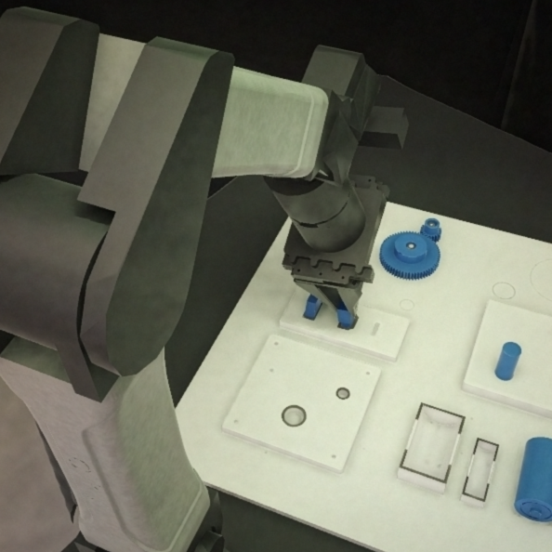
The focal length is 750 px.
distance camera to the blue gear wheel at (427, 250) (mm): 781
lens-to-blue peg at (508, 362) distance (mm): 648
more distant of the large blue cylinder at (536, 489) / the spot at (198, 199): large blue cylinder at (536, 489)
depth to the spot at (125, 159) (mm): 260
